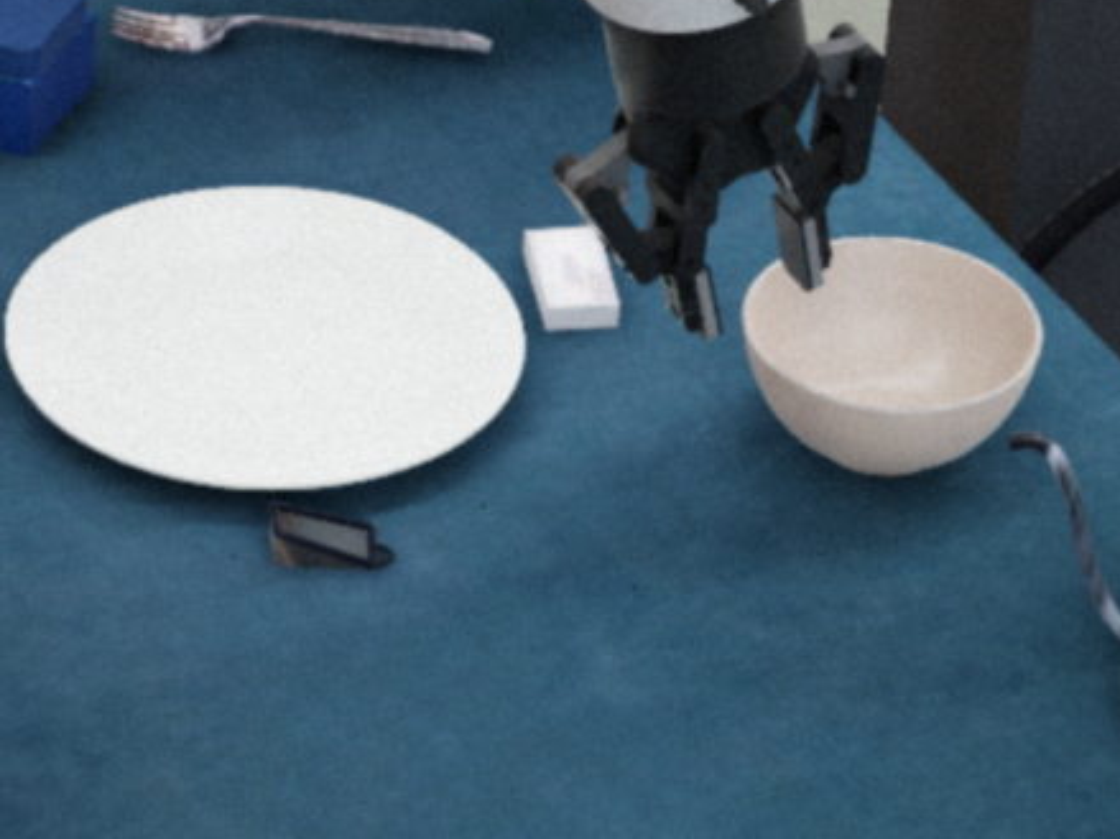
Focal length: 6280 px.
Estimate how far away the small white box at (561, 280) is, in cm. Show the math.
Real size ≈ 3.3 cm
Opposite edges: (533, 288), (609, 267)
Size in pixels = sqrt((609 - 533)^2 + (288 - 267)^2) = 79 px
Distance = focal length * real size / size in pixels = 6280 * 3.3 / 79 = 262.3 cm
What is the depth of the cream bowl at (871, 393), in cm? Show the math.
Real size ≈ 11.8 cm
Opposite edges: (748, 355), (1038, 355)
Size in pixels = 1038 - 748 = 290 px
Distance = focal length * real size / size in pixels = 6280 * 11.8 / 290 = 255.5 cm
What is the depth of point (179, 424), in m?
2.496
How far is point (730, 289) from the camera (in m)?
2.609
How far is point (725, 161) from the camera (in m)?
2.376
